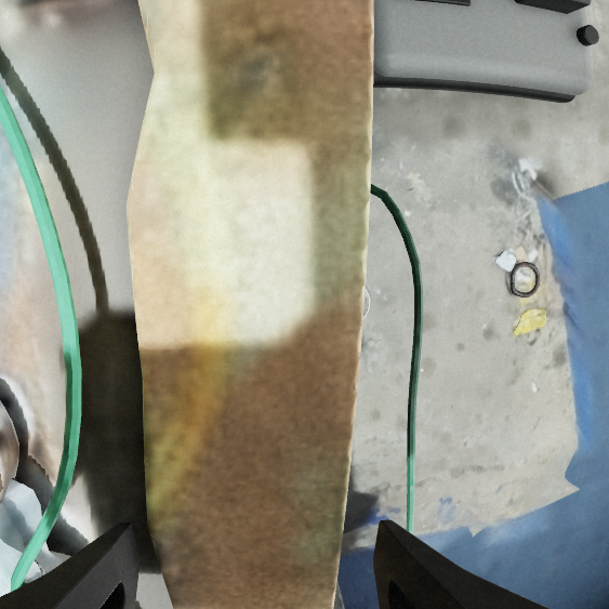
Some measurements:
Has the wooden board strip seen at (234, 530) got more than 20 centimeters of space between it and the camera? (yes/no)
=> No
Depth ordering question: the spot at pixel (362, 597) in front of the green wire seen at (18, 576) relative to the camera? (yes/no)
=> No
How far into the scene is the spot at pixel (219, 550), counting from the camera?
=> About 10.0 centimeters
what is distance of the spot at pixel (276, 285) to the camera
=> About 8.7 centimeters
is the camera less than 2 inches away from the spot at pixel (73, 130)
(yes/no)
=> No
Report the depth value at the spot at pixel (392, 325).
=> About 110.4 centimeters
